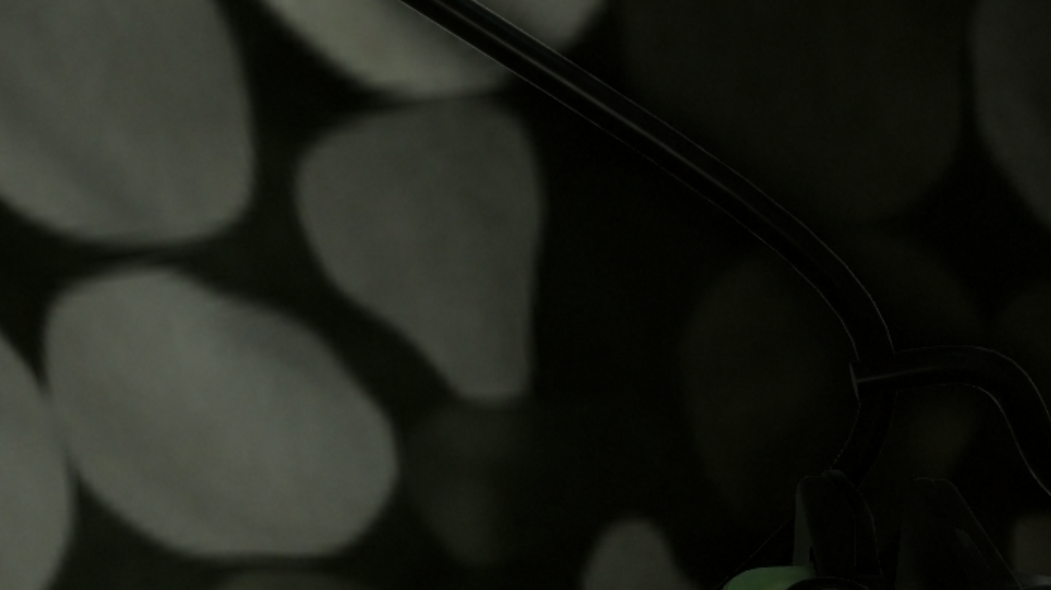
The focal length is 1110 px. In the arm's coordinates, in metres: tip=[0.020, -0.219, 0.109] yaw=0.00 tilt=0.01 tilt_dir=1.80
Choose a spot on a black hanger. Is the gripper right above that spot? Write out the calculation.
Black hanger: pixel (876, 355)
Where the gripper would land: (850, 483)
Error right in the picture ≈ 0.000 m
Error up in the picture ≈ 0.025 m
Picture right, in the arm's axes = (cos(yaw), sin(yaw)) = (cos(0.00), sin(0.00)) = (1.000, 0.000)
Picture up, in the arm's axes = (-sin(yaw), cos(yaw)) = (0.000, 1.000)
Move = error right * picture right + error up * picture up = 0.000 * (1.000, 0.000) + 0.025 * (0.000, 1.000) = (0.000, 0.025) m
Goal = tip + move = (0.020, -0.219) + (0.000, 0.025) = (0.020, -0.194) m
Length of the move = sqrt(0.000^2 + 0.025^2) = 0.025 m
Lined up (within 0.02 m)? 0.025 >= 0.02, so no
